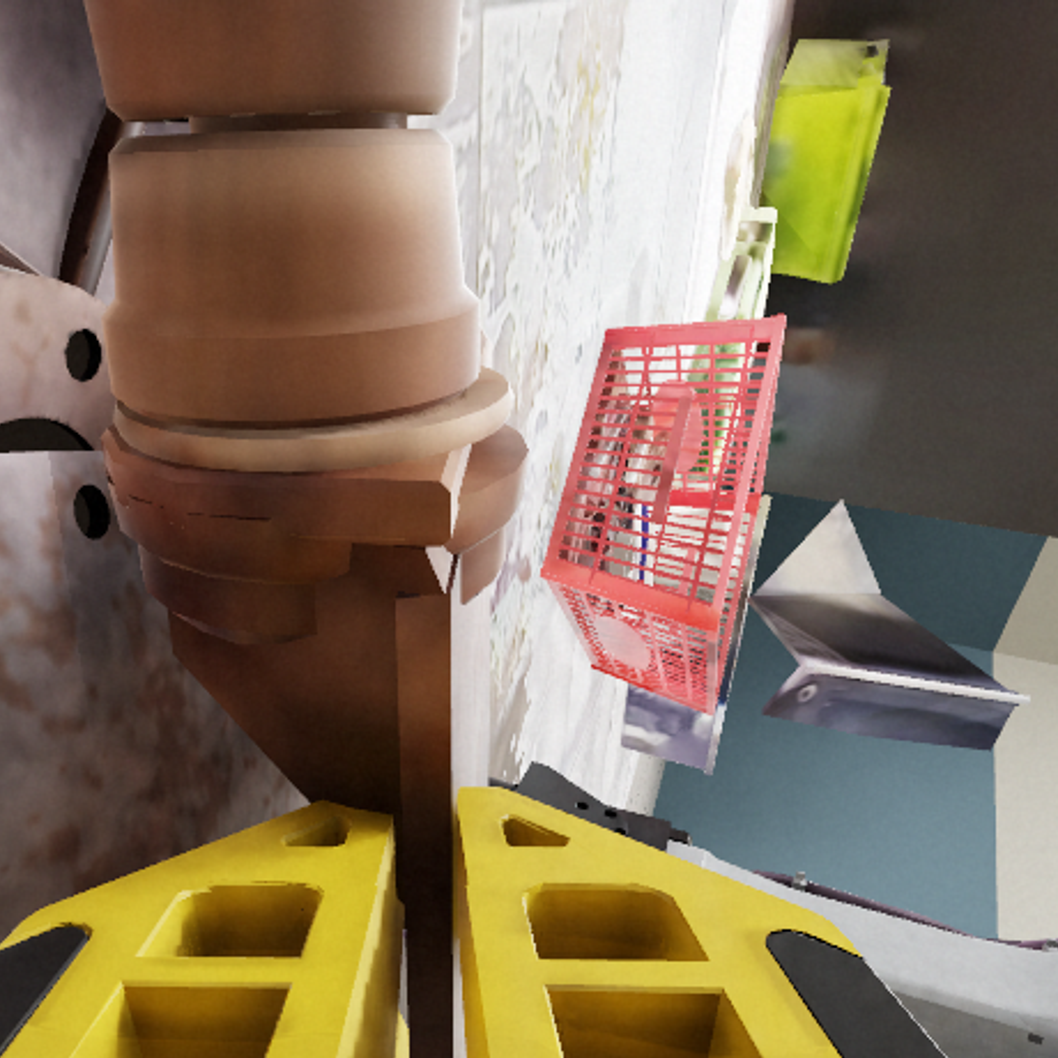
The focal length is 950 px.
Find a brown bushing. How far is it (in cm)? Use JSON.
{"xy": [240, 295], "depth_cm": 7.3}
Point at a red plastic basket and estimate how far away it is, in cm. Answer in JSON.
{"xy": [622, 654], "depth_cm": 95.4}
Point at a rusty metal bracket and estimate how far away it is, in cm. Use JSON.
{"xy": [405, 523], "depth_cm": 7.3}
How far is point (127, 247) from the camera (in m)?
0.077
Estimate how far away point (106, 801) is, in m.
0.165
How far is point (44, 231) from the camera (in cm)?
17.6
